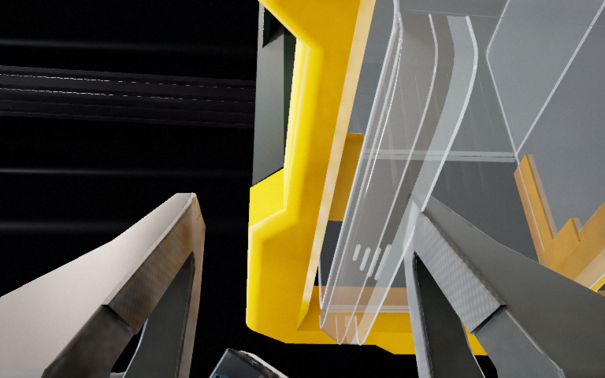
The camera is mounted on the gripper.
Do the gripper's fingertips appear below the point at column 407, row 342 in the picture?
No.
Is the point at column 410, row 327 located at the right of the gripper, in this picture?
Yes.
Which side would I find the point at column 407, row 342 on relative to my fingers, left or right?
The point at column 407, row 342? right.
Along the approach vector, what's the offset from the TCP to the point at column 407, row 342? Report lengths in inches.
Around 1 in forward.
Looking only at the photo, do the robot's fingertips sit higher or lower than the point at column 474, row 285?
The robot's fingertips are higher in the photo.
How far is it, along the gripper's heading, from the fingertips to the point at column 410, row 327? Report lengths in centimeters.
Estimated 2 cm.
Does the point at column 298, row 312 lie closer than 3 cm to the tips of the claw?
No.
